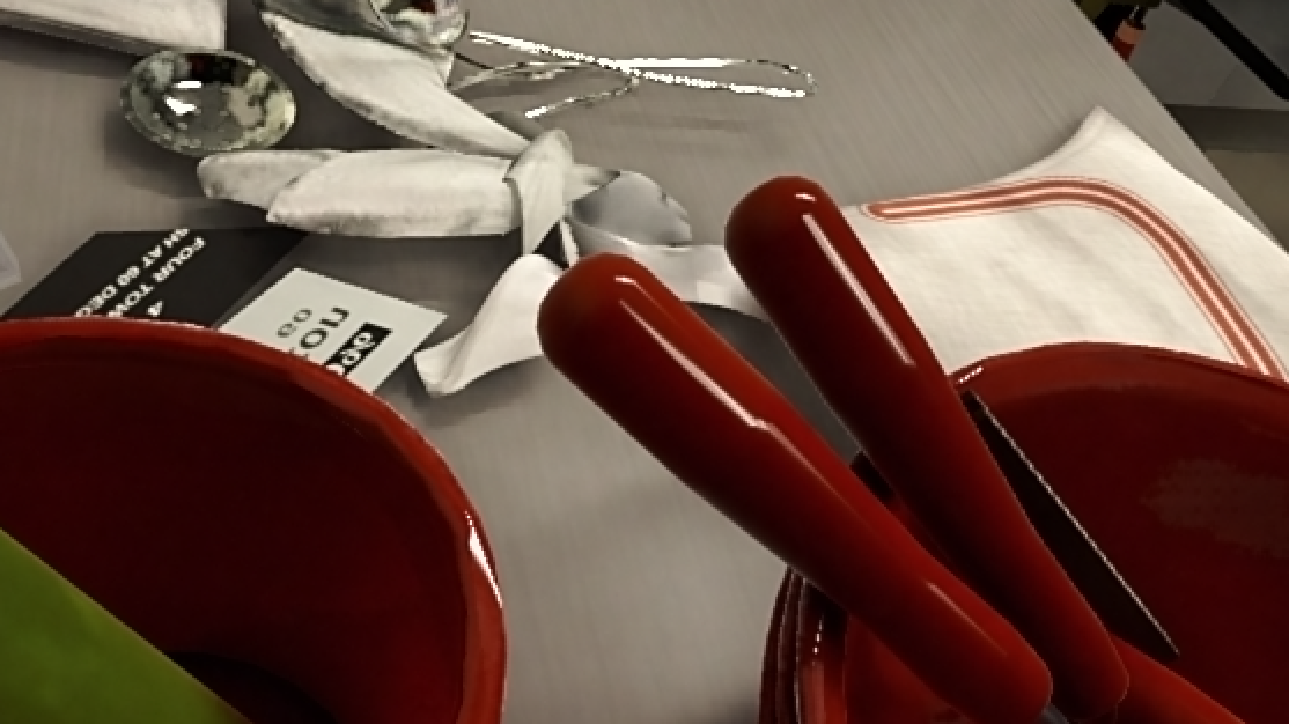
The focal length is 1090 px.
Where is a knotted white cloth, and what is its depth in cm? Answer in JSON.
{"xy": [535, 176], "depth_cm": 26.2}
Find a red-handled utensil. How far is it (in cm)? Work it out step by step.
Position in the image: (924, 433)
Edges: (903, 504), (988, 448)
Apparent size = √((988 − 903)² + (504 − 448)²) = 102 px
Actual size ≈ 1.4 cm
Depth = focal length × actual size ÷ apparent size = 1090 × 1.4 ÷ 102 = 15.0 cm
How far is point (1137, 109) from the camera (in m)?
0.412
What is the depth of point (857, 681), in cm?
18.7
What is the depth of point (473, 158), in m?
0.265
